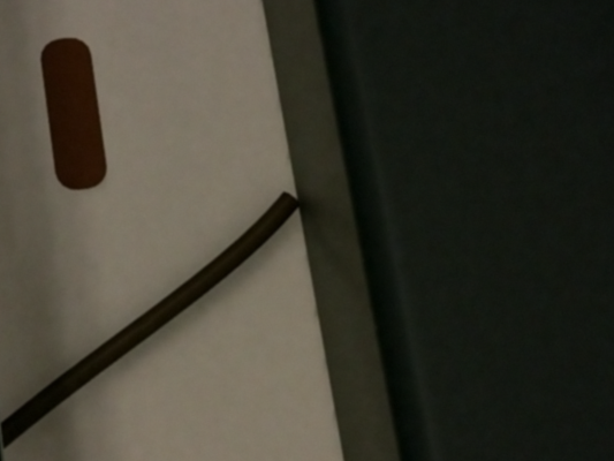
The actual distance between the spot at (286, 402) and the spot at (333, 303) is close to 3.4 cm.
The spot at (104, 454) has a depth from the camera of 28.1 cm.
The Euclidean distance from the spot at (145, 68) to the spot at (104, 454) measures 8.5 cm.
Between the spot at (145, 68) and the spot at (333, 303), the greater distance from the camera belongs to the spot at (145, 68).
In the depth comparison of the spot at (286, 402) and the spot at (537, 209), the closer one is the spot at (537, 209).
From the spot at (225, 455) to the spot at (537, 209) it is 9.3 cm.
